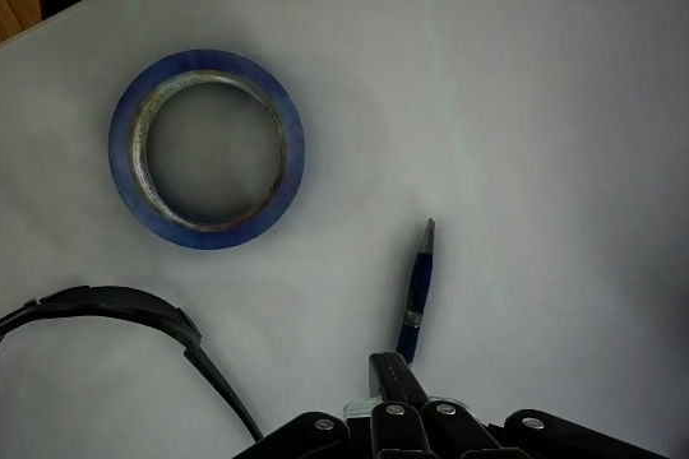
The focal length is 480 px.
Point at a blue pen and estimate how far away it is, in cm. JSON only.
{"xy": [420, 276], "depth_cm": 25.6}
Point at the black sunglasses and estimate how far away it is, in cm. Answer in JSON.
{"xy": [102, 298], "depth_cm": 23.3}
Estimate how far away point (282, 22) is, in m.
0.244
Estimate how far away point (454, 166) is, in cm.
25.7
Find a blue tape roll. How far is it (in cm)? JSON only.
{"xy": [124, 163], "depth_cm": 23.0}
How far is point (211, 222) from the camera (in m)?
0.250
